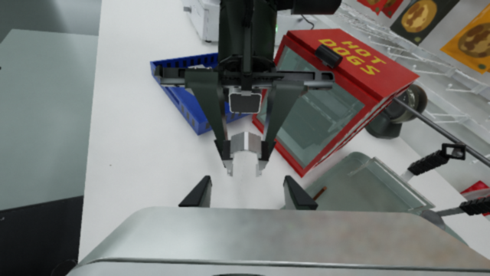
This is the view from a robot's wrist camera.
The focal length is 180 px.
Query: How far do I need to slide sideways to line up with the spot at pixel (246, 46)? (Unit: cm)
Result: 0.1 cm to the left to line up with the spot at pixel (246, 46).
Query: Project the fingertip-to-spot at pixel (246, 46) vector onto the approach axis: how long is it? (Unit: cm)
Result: About 9.2 cm, forward only.
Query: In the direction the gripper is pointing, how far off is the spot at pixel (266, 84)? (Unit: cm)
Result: The spot at pixel (266, 84): 9.7 cm.
